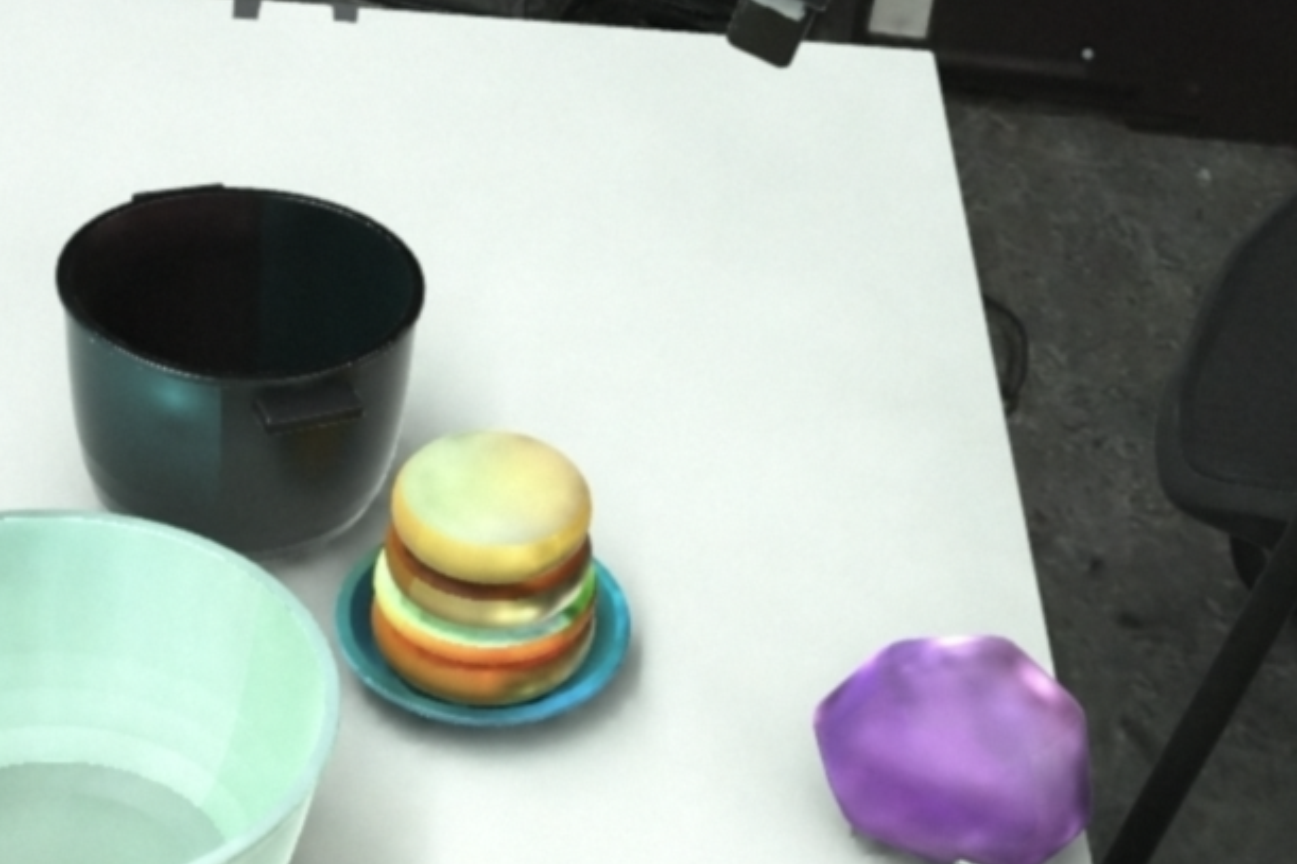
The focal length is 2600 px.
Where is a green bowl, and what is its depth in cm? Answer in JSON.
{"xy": [1, 841], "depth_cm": 75.7}
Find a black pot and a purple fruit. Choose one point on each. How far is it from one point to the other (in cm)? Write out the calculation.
Black pot: pixel (215, 353), depth ≈ 92.1 cm
Purple fruit: pixel (962, 731), depth ≈ 74.6 cm
Gap across the image ≈ 26.8 cm
Depth gap = 92.1 - 74.6 = 17.5 cm
Distance = sqrt(gap across the image^2 + depth gap^2) = sqrt(26.8^2 + 17.5^2) = 32.0 cm
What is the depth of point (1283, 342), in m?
1.660
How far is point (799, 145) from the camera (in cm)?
109.8
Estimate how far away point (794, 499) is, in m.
0.912
